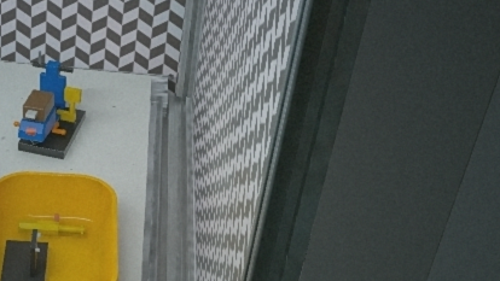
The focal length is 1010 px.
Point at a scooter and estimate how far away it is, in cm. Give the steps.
Location: (35, 107)
Opposite edges: (34, 144), (60, 62)
Size in pixels = √((60 − 34)² + (144 − 62)²) = 86 px
True size ≈ 13.2 cm
Distance = focal length × true size / size in pixels = 1010 × 13.2 / 86 = 155.0 cm
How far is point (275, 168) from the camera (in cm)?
55.7
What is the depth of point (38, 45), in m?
1.696
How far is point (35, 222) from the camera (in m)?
1.315
